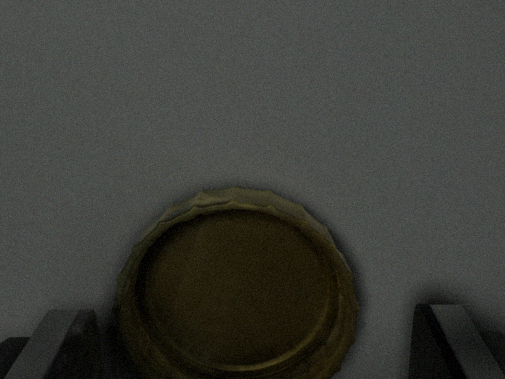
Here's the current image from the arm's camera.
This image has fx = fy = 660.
fingertip centering move for the small disc at 258,276 (m): 0.000 to the left, 0.006 up
jaw alignment to point 242,371 (m): 0.003 to the left, 0.014 down
fingers to point 165,333 forward along the gripper's axis (m): 0.016
